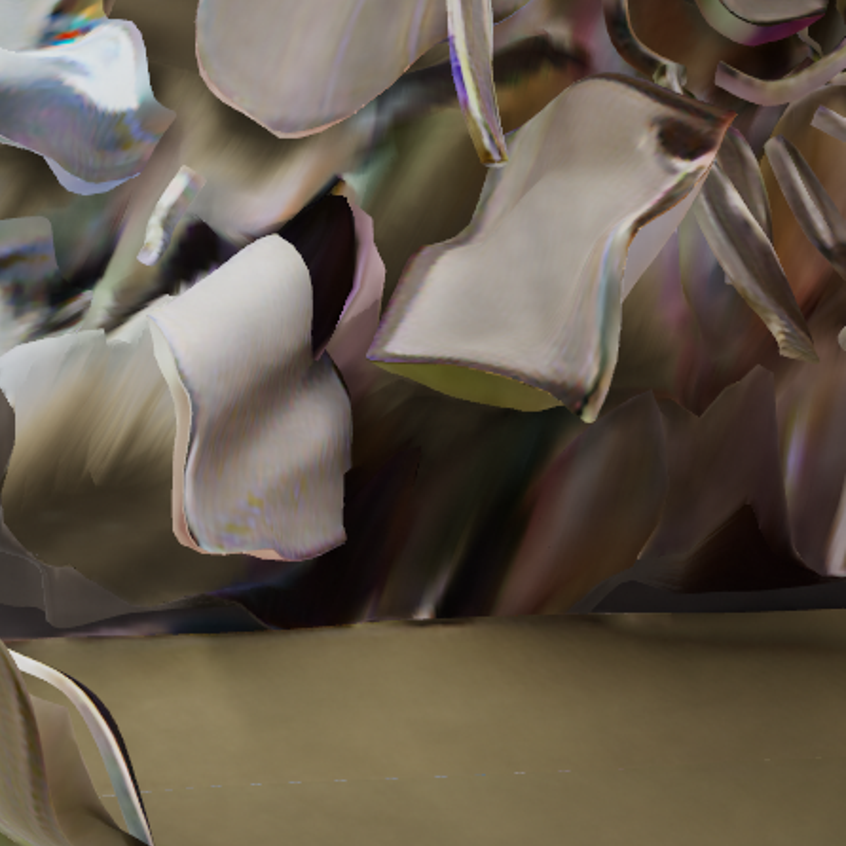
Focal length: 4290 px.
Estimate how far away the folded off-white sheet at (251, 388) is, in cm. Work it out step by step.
Actual size: about 9.6 cm
Endpoints: (235, 254), (273, 559)
Size in pixels = sqrt((273 - 235)^2 + (559 - 254)^2) = 307 px
Distance = focal length * actual size / size in pixels = 4290 * 9.6 / 307 = 134.1 cm
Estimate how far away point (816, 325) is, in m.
1.34
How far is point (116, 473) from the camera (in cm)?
140.2
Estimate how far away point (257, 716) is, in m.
1.28
